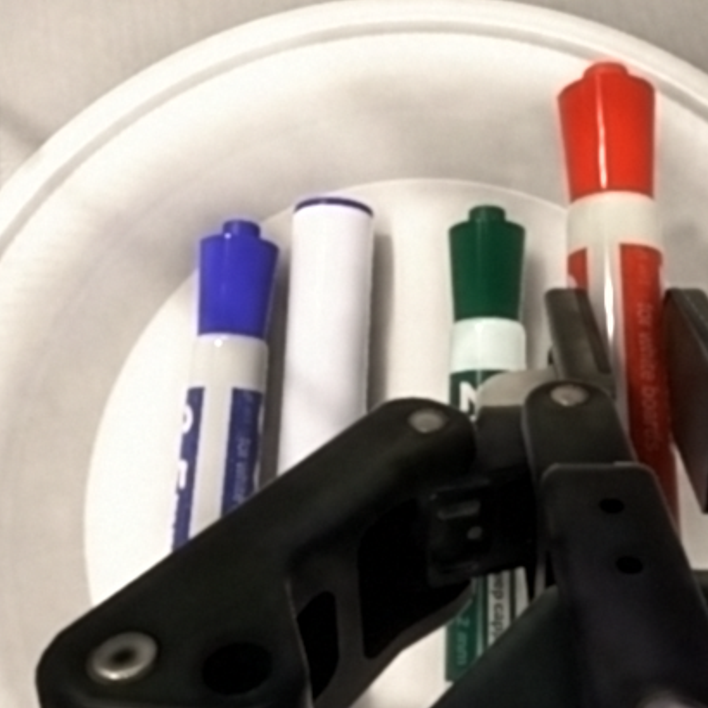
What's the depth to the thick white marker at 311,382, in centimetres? Roughly 22cm from the viewpoint.
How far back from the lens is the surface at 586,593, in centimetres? Somewhere near 9cm.
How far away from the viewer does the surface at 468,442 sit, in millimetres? Looks like 121mm.
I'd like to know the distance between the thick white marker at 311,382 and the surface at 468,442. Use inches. Approximately 4in.
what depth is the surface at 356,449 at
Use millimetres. Roughly 118mm from the viewpoint.
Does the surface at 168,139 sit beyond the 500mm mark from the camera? nope
